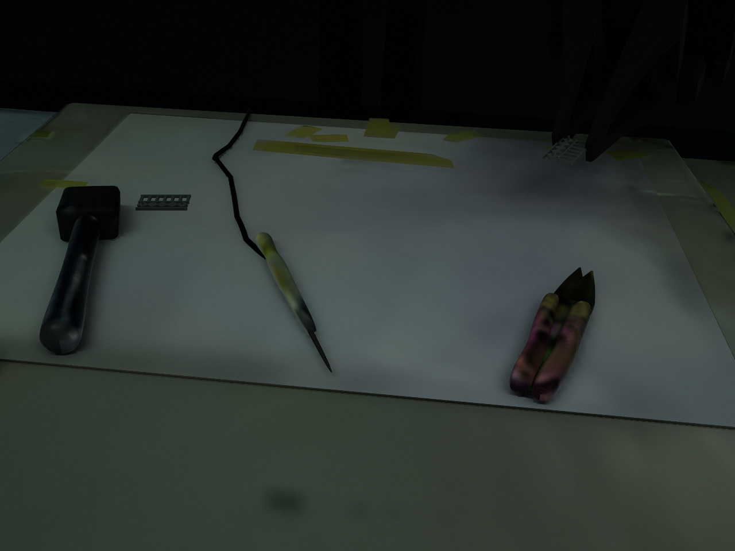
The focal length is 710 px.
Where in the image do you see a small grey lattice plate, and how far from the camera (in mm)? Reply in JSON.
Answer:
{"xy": [573, 151], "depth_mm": 361}

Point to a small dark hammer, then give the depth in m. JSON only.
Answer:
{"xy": [62, 323], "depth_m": 0.285}

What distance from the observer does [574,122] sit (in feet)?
1.264

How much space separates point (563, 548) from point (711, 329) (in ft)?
0.485

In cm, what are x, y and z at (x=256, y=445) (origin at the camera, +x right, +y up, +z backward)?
(-4.0, -6.1, -25.7)

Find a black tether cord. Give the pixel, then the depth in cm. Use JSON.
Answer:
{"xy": [224, 169], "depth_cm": 43.6}

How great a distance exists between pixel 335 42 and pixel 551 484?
869mm

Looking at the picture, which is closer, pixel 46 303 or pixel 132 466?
pixel 132 466

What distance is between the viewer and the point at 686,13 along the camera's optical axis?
14.27 inches

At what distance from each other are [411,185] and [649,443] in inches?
8.65

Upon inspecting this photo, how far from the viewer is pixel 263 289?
1.103 feet

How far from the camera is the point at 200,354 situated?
29.5 centimetres

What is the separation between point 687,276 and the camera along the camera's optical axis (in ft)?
1.176

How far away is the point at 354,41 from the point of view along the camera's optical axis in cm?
102.7

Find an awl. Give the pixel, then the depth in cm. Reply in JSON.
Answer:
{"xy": [274, 260], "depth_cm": 34.4}

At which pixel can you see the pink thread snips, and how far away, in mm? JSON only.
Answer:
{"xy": [529, 373], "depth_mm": 277}

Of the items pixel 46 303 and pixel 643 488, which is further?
pixel 46 303

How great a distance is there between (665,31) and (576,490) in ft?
0.770

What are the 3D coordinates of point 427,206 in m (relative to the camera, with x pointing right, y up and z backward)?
(0.035, 0.040, -0.411)

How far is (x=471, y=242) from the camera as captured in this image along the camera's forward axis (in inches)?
14.92

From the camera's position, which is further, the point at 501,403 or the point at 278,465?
the point at 501,403

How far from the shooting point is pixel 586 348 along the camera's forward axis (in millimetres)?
308
